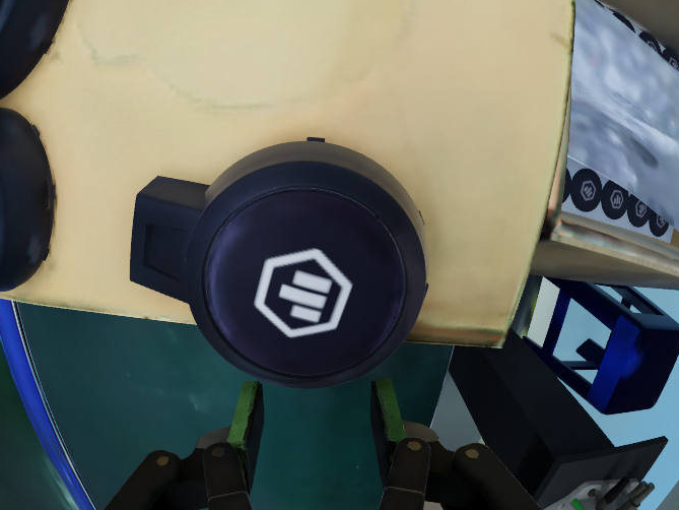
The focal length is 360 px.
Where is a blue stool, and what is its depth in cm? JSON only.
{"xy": [632, 336], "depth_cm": 63.6}
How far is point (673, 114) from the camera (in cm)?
32.0
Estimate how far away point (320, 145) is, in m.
0.112
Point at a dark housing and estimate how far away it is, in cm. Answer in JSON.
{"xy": [195, 222], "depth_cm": 10.9}
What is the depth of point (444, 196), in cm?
13.0
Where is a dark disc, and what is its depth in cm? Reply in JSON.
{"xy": [583, 201], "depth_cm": 40.4}
